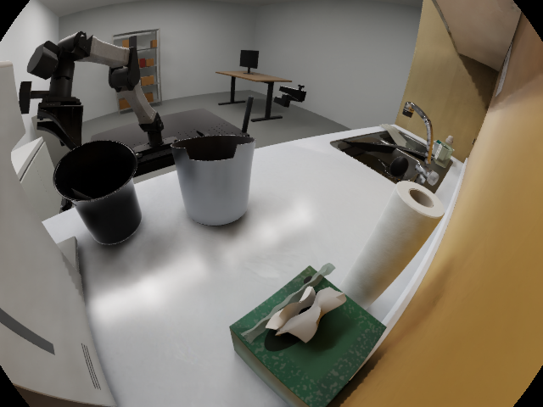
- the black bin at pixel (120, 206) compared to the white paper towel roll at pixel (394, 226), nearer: the white paper towel roll
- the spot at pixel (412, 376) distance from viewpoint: 9 centimetres
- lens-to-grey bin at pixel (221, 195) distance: 38 centimetres
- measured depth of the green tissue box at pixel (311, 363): 16 centimetres
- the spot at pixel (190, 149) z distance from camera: 44 centimetres
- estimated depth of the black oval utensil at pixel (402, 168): 73 centimetres
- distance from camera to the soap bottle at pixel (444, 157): 88 centimetres
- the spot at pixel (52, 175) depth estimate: 129 centimetres
